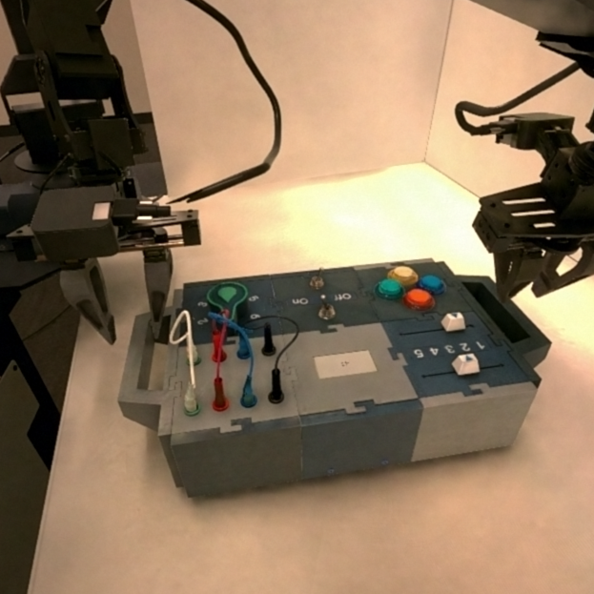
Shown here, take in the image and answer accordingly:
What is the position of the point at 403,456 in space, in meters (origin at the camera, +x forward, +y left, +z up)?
(0.390, -0.095, -0.142)

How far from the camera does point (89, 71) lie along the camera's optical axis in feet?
1.037

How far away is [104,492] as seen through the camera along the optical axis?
1.285 ft

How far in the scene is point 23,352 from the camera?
668 mm

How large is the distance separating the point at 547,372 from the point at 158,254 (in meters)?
0.439

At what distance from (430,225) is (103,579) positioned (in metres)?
0.691

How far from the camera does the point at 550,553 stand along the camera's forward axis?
34.4 cm

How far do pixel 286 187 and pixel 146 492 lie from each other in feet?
2.295

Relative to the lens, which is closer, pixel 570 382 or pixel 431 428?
pixel 431 428

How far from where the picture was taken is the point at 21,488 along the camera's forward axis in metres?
0.615

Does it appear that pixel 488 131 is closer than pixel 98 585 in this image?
No

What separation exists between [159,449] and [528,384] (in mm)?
343

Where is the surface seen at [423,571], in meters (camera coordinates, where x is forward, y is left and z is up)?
(0.335, -0.097, -0.211)

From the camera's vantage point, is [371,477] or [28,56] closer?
[371,477]

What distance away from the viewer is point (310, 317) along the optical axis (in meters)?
0.448

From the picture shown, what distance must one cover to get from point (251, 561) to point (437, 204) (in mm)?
717

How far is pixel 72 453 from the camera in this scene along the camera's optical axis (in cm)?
42.5

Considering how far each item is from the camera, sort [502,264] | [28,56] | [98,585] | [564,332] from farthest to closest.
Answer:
[564,332], [28,56], [502,264], [98,585]

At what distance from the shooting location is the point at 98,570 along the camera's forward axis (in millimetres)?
340

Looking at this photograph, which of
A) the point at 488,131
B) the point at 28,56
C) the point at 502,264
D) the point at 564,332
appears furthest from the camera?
the point at 564,332

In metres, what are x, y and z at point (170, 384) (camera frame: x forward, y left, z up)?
(0.377, 0.110, -0.076)

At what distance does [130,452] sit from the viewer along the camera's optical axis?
1.392ft

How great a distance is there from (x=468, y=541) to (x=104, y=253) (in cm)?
35.3
